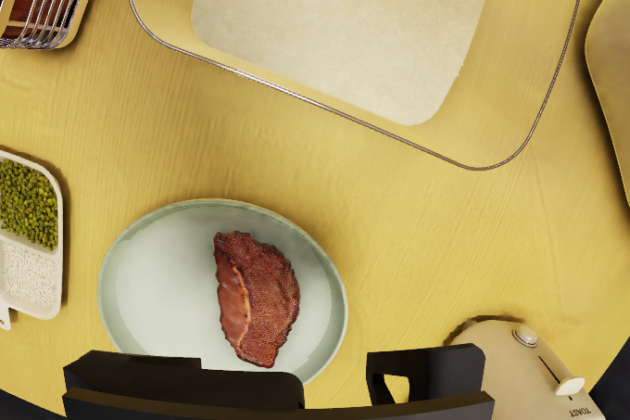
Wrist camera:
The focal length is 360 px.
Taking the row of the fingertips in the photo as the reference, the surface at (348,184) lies above it.
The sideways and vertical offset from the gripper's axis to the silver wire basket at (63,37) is 0.16m to the left and 0.20m up.
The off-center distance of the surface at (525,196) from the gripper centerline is 0.22m to the right.
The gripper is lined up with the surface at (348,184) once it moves 0.05m to the right and 0.10m up.
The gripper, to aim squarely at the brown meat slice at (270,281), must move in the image up.
